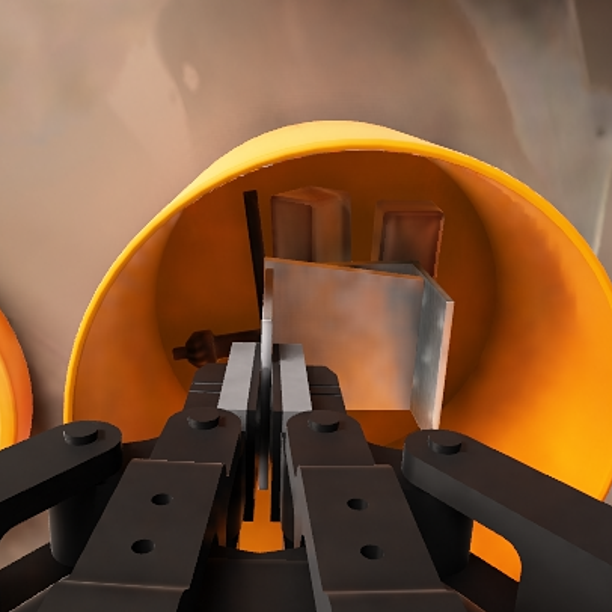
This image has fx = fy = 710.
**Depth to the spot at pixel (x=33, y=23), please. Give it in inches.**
About 7.9 inches.

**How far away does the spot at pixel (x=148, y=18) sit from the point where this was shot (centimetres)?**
About 20.0 centimetres.

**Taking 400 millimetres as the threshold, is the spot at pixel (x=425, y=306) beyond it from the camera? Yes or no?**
No.

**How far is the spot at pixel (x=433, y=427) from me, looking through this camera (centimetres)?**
About 17.8 centimetres.

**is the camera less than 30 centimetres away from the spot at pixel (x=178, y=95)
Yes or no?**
Yes.

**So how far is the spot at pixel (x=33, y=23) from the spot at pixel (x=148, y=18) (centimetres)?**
About 3.3 centimetres.

